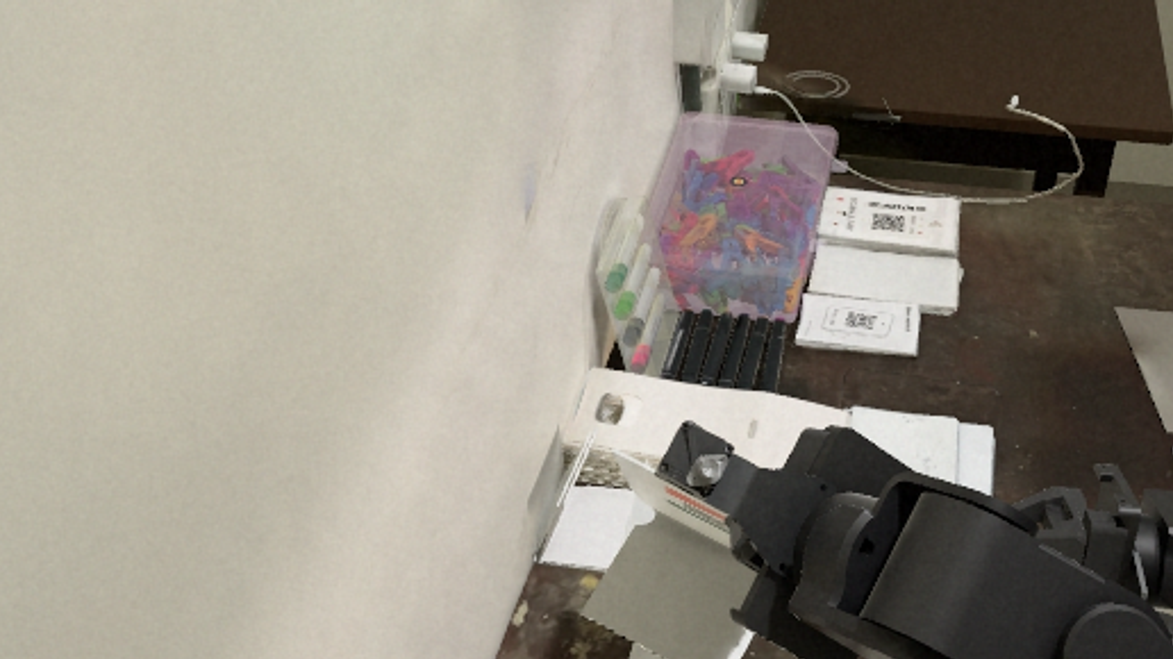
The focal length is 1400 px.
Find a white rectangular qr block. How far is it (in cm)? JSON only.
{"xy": [880, 323], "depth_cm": 147.2}
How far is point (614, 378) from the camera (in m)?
1.357
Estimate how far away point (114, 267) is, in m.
0.536
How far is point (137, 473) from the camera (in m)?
0.570
